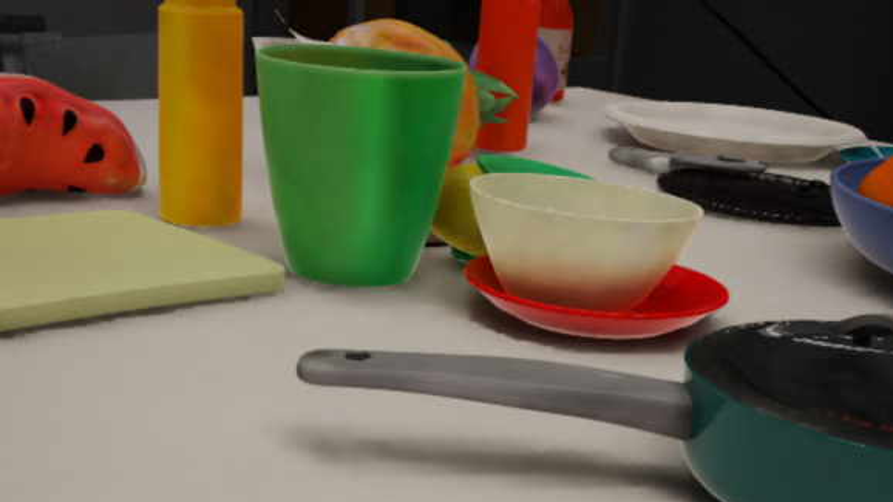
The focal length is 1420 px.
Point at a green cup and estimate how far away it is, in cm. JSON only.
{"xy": [393, 133], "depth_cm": 49.4}
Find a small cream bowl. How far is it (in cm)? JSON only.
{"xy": [581, 266], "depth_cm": 46.5}
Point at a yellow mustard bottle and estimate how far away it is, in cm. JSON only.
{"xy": [190, 94], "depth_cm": 57.7}
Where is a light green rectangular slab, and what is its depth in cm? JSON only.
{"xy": [54, 266], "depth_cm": 47.9}
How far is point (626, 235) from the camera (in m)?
0.459
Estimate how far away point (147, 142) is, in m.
0.785
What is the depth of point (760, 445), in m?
0.322
